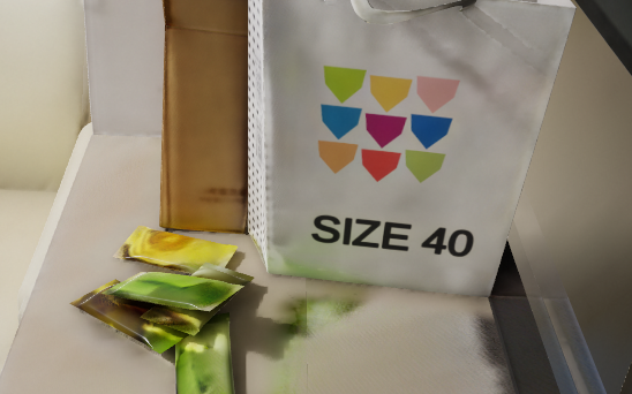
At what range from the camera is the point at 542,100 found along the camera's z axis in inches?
34.18

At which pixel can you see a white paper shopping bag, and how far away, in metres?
(420, 114), 0.894 metres

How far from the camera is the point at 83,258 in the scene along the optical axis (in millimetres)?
1060

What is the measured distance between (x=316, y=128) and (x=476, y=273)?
28.0 centimetres

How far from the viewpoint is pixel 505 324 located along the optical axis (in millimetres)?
1009

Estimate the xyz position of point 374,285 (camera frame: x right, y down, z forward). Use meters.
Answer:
(0.072, 0.110, 1.056)

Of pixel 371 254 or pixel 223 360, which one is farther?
pixel 371 254

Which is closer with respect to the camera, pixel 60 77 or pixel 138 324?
pixel 138 324

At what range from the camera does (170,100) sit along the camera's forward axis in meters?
1.009

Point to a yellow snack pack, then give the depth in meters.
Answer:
(213, 252), 1.064 meters

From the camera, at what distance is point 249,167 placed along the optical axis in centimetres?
105.2

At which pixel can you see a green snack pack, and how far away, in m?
(171,292), 0.925 m

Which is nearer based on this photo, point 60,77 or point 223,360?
point 223,360

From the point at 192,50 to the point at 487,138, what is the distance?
13.73 inches

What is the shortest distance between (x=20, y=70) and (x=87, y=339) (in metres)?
0.962

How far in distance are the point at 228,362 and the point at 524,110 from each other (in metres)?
0.409

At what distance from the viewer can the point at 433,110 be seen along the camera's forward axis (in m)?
0.889

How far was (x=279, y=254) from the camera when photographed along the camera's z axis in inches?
40.79

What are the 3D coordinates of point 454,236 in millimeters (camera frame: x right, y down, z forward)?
(163, 47, 995)

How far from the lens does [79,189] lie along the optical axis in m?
1.181
